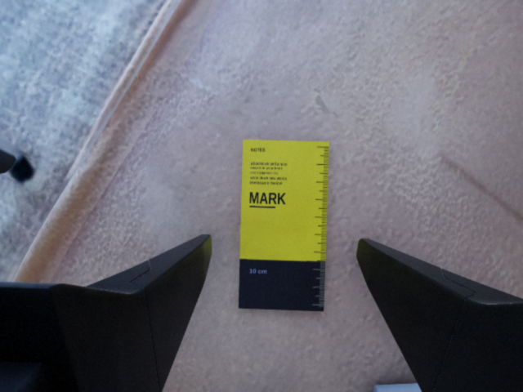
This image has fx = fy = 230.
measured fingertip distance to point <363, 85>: 10cm
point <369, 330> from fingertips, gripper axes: 5cm to the right, 6cm down, 1cm forward
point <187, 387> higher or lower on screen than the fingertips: Lower
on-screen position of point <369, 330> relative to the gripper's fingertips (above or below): Below
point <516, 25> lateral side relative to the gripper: Right
